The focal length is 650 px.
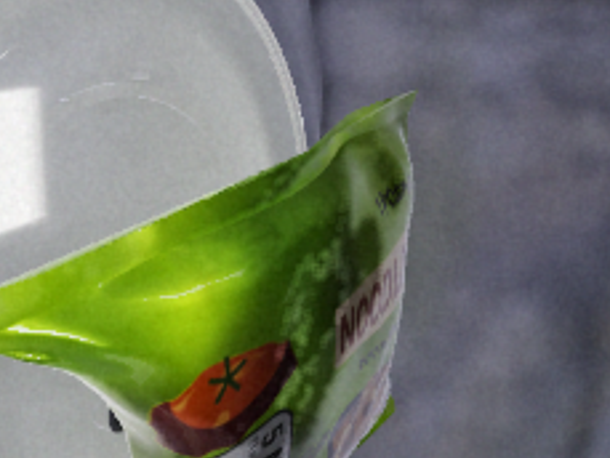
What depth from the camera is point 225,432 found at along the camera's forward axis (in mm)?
136

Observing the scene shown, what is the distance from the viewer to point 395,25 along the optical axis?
262mm

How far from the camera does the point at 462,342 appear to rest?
29.0 centimetres

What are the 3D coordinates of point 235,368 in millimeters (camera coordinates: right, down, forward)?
(-14, 29, 132)

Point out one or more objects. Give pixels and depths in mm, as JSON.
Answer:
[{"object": "green noodle packet", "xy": [185, 355], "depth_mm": 120}]

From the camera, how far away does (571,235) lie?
0.879 feet

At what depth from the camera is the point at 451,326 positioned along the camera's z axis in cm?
29.1

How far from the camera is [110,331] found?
4.24 inches

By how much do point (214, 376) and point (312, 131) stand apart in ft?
0.584

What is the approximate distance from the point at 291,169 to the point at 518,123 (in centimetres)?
15.4

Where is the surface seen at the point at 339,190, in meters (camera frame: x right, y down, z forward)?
(0.009, -0.010, 0.168)

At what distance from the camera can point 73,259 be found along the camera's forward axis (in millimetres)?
102

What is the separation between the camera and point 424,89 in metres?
0.279
